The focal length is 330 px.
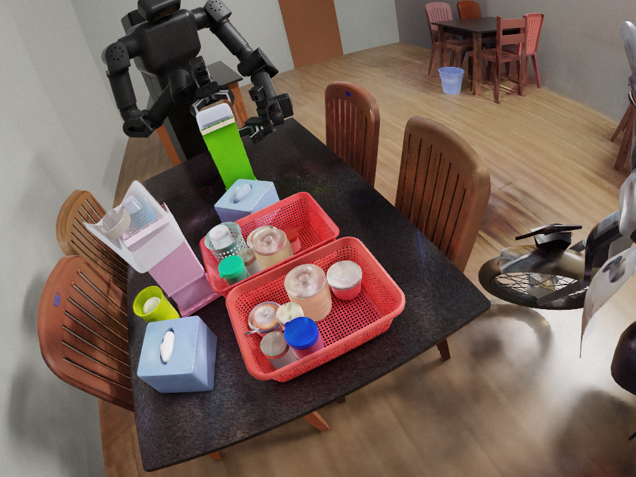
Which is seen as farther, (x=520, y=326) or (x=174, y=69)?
(x=520, y=326)

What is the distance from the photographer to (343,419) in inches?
45.10

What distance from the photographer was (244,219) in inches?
32.49

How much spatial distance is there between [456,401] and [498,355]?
0.893 feet

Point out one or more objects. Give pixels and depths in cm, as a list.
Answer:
- blue tissue box (174, 348): 58.8 cm
- pink caddy (139, 215): 42.9 cm
- large jar (303, 284): 62.3 cm
- chair (54, 302): 61.5 cm

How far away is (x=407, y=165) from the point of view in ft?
3.124

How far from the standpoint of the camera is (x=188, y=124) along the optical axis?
1.465m

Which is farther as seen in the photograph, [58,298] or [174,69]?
[174,69]

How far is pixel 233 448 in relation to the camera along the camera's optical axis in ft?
3.672

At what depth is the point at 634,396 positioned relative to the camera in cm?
82.8

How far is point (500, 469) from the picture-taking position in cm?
85.9

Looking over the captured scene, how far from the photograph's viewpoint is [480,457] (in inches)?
36.06

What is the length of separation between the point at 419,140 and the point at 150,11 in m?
1.026

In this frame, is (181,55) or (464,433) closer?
(464,433)

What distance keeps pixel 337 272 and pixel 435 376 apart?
32.14 inches

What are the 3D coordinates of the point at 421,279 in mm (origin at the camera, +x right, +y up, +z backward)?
(228, -91, -702)

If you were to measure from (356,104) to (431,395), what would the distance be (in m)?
1.128

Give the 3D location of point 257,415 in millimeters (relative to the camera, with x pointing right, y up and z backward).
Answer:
(-113, -330, -553)
